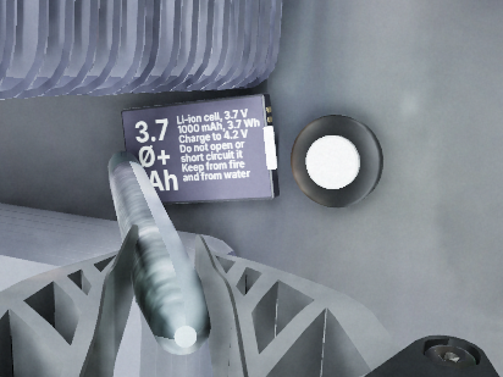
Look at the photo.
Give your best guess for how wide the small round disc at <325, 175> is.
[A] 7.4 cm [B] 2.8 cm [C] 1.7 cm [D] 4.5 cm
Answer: [B]
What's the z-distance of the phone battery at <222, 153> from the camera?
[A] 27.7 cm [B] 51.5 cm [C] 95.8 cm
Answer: [A]
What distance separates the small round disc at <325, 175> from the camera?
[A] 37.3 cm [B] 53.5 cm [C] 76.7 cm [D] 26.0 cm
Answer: [D]
